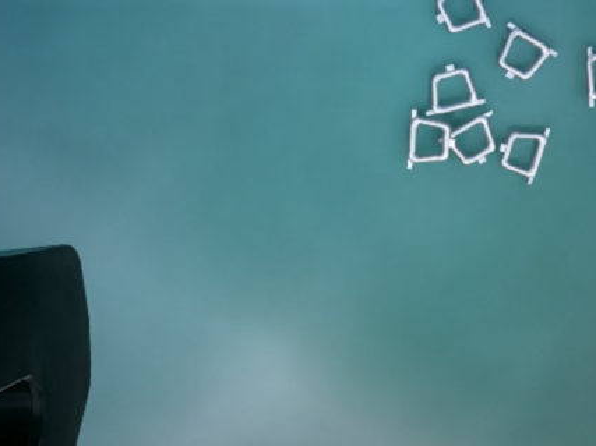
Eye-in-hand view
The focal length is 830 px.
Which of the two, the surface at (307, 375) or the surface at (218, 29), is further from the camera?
the surface at (307, 375)
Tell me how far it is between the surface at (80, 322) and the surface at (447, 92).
~4 inches
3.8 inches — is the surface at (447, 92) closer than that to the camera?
no
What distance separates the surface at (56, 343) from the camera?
~3 inches
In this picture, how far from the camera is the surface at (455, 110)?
~7 inches
